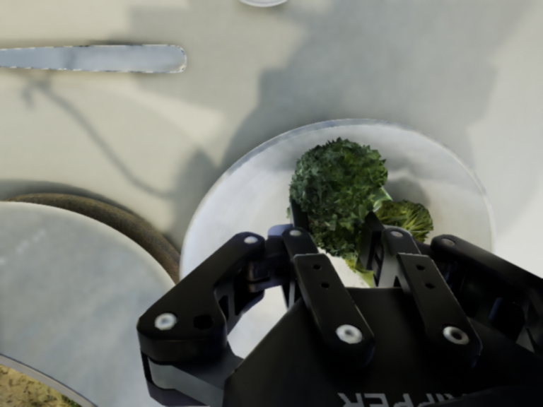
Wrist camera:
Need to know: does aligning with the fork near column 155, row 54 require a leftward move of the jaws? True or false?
true

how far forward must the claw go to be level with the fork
1.4 inches

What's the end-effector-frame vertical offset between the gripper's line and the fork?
up by 3.3 inches

